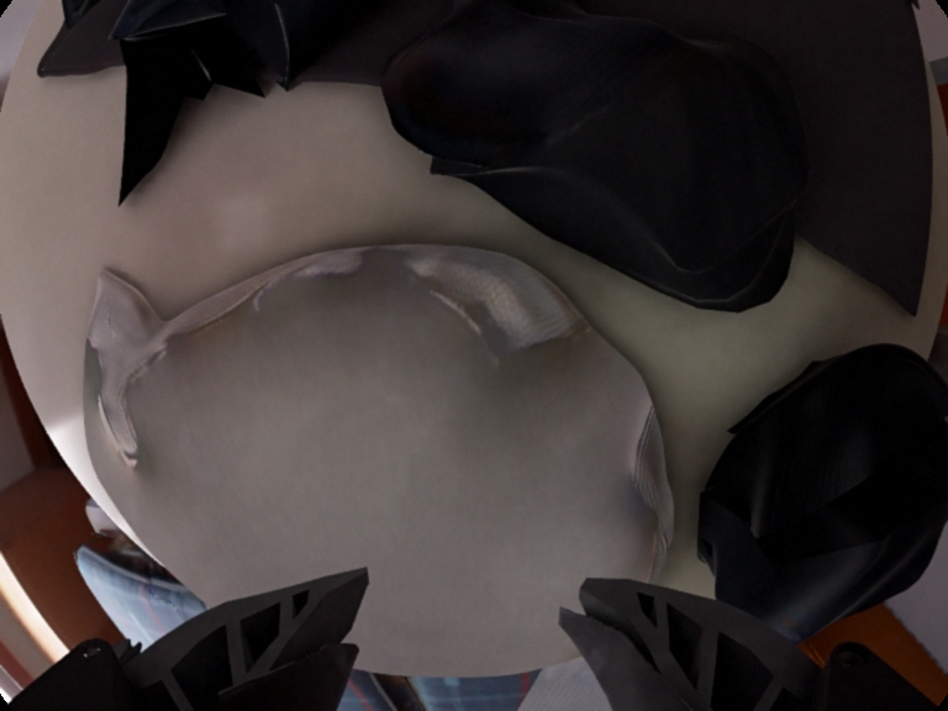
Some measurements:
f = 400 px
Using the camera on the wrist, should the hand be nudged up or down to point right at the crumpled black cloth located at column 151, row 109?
up
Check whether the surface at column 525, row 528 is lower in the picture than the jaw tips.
no
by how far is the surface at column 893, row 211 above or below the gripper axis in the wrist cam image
up: 14.6 centimeters
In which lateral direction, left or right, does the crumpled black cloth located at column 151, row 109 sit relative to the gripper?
left
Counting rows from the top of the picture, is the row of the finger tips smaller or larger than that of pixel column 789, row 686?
smaller
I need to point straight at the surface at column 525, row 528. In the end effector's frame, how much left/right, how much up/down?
right: 2.3 centimeters and down: 2.0 centimeters
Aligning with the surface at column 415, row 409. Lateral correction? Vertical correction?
left: 2.0 centimeters and up: 3.7 centimeters
